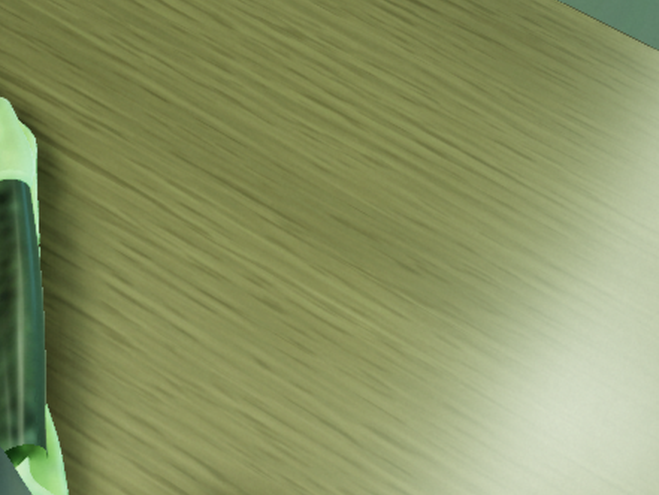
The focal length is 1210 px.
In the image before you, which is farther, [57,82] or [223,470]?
[57,82]

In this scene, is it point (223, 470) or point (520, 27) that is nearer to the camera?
point (223, 470)

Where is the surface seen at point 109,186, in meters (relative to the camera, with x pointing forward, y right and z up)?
(0.209, -0.038, 0.011)

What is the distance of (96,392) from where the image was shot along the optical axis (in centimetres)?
19.0

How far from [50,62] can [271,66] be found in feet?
0.13

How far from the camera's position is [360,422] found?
19.2cm

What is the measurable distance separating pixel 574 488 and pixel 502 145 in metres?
0.07

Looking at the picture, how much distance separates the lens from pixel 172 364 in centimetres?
19.4

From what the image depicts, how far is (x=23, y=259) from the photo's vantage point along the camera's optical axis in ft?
0.61

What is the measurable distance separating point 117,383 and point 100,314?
13 millimetres

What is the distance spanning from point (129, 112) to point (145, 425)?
60mm

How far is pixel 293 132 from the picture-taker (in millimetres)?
218

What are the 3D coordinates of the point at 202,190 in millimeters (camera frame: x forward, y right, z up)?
(210, -22, 10)

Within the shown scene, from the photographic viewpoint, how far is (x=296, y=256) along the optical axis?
20.5cm

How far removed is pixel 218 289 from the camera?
201 mm

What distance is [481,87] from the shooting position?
0.23 meters

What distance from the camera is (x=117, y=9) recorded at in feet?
0.75

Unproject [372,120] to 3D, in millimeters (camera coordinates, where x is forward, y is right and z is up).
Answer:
(221, 8, 23)

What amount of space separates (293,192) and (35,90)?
5.1 centimetres

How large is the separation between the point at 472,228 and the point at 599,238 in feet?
0.07
